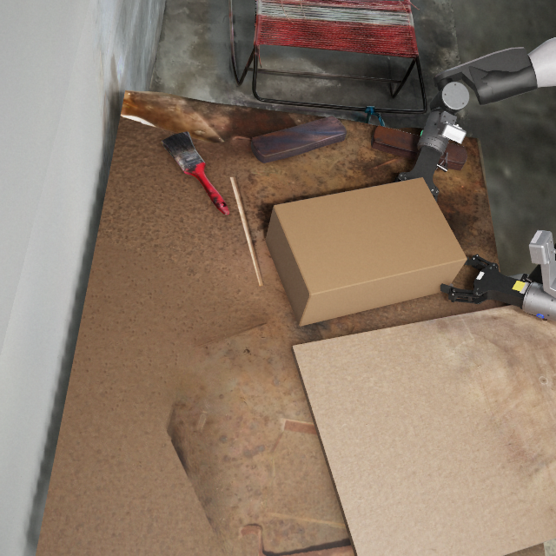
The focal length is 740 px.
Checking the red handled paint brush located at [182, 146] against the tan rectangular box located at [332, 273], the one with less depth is the tan rectangular box.
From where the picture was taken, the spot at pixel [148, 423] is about 1.2 m away.
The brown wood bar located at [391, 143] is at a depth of 1.6 m.
